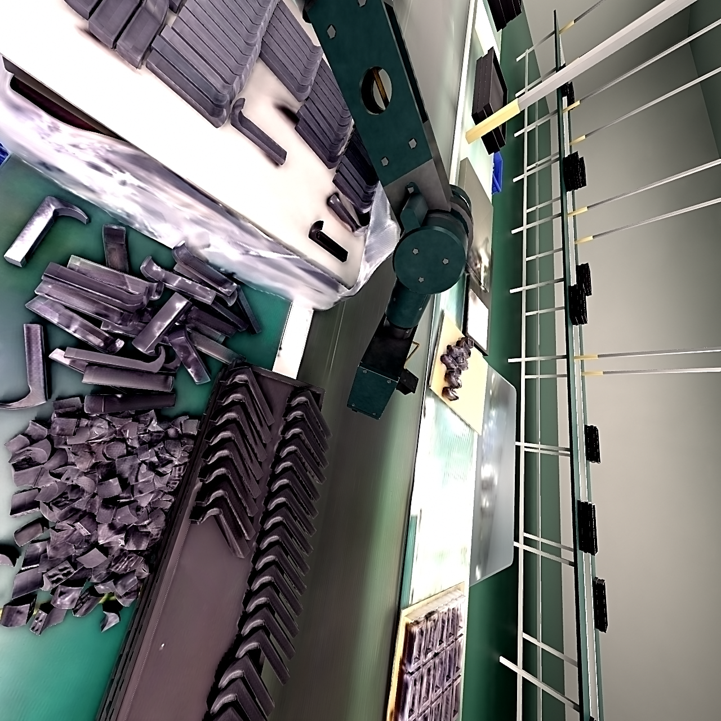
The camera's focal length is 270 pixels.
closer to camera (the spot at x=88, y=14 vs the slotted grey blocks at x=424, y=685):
The spot at x=88, y=14.
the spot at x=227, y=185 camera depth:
41.8 cm.
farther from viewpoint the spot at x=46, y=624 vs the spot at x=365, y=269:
The spot at x=365, y=269.
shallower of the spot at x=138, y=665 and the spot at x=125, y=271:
The spot at x=138, y=665.
